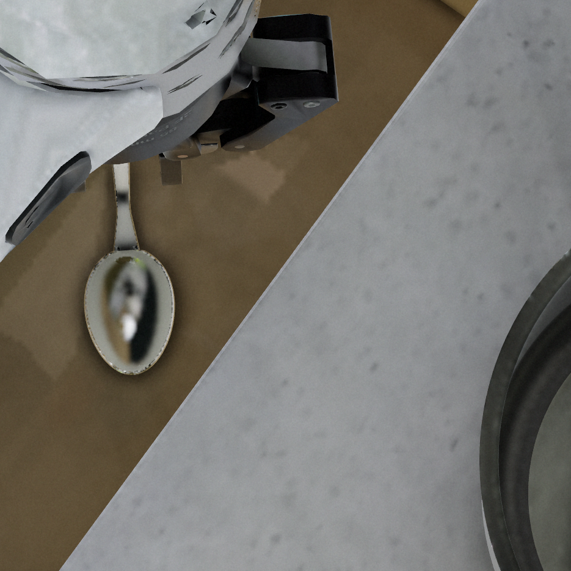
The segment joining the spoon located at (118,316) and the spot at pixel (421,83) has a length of 20.5 centimeters.
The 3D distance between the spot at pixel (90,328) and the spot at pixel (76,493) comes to 6.4 centimeters.
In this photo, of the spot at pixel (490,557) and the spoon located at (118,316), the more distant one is the spoon located at (118,316).
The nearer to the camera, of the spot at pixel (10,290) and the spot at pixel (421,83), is the spot at pixel (421,83).
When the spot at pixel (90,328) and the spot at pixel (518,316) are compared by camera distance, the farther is the spot at pixel (90,328).
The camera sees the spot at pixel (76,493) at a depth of 110.3 centimeters.
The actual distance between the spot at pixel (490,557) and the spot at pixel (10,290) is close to 26.8 centimeters.
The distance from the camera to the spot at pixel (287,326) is 94.2 centimeters.
